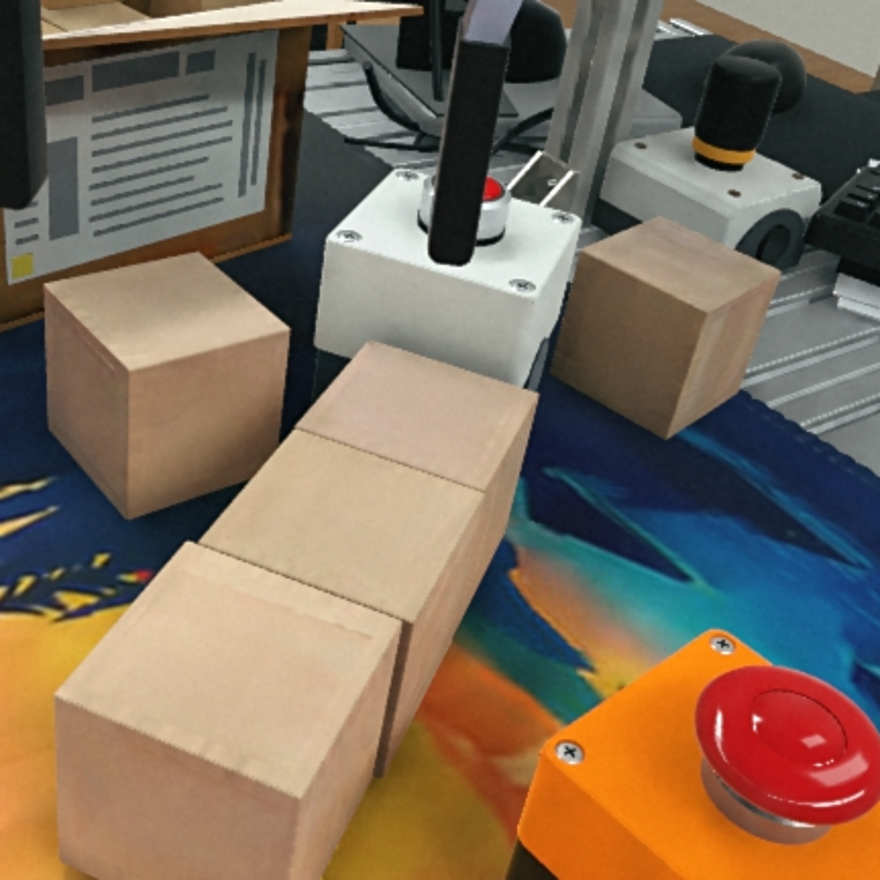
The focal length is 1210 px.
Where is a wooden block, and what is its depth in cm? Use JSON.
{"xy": [149, 394], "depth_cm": 37.1}
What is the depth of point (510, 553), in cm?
40.8
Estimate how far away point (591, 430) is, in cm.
47.6
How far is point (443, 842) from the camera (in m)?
0.31
